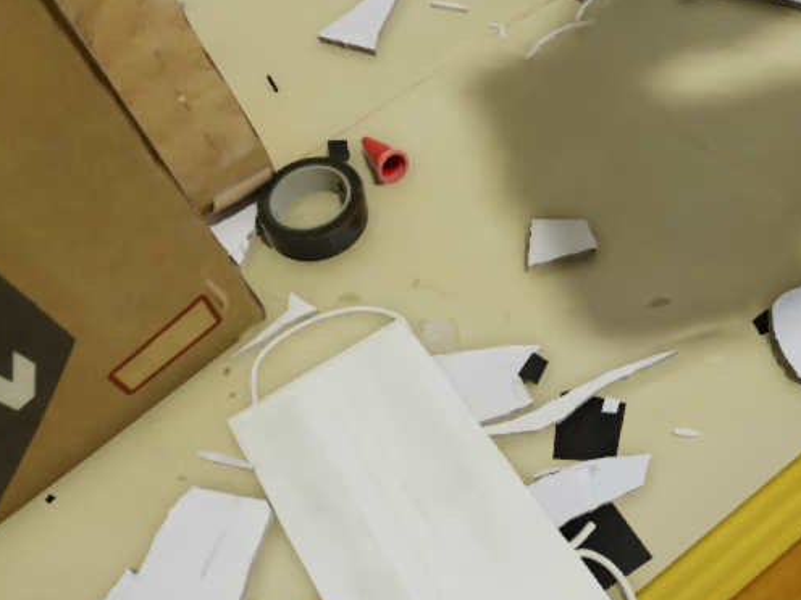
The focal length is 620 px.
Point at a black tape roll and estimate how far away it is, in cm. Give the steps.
Position in the image: (327, 173)
Endpoints: (265, 231), (363, 182)
Span in the image = √((363 - 265)² + (231 - 182)²) = 110 px
True span ≈ 5.7 cm
Depth = focal length × true span / span in the image = 620 × 5.7 / 110 = 32.1 cm
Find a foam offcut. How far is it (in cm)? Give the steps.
Position in the image: (599, 486)
Endpoints: (541, 507), (650, 454)
Span in the image = √((650 - 541)² + (507 - 454)²) = 121 px
True span ≈ 4.8 cm
Depth = focal length × true span / span in the image = 620 × 4.8 / 121 = 24.6 cm
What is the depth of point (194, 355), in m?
0.297
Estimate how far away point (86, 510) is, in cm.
28.5
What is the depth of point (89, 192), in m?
0.202
